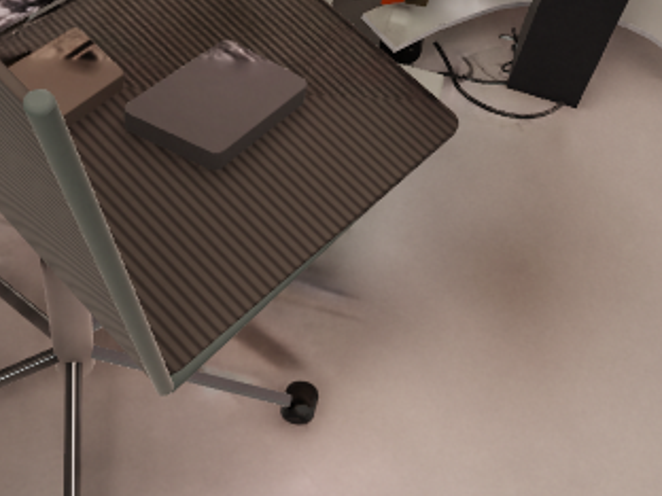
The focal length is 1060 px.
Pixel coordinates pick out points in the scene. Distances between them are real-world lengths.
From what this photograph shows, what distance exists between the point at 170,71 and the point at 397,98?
276 mm

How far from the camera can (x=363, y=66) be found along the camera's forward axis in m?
1.33

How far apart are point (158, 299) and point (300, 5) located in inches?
18.90

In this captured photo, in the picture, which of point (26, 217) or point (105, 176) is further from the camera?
point (105, 176)

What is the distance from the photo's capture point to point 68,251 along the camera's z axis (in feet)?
2.92

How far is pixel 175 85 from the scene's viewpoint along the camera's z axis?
1.23m

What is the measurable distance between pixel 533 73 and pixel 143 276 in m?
1.07

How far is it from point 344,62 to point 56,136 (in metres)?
0.75

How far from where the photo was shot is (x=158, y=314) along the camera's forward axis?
1095mm

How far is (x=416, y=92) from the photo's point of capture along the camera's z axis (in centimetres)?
132.3

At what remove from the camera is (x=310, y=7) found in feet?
4.53

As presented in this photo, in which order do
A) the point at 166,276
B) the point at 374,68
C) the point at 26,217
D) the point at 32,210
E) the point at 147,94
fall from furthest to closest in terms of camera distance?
the point at 374,68 → the point at 147,94 → the point at 166,276 → the point at 26,217 → the point at 32,210

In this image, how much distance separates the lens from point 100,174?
1.18m

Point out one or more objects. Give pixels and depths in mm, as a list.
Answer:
- office chair (134, 257): 1130 mm
- grey box (259, 90): 1245 mm

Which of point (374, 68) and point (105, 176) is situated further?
point (374, 68)

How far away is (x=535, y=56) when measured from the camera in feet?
6.29

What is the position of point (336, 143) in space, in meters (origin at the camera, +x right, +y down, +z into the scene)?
(0.007, -0.124, 1.257)

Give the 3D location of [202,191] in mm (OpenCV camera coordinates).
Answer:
(-141, -63, 1190)
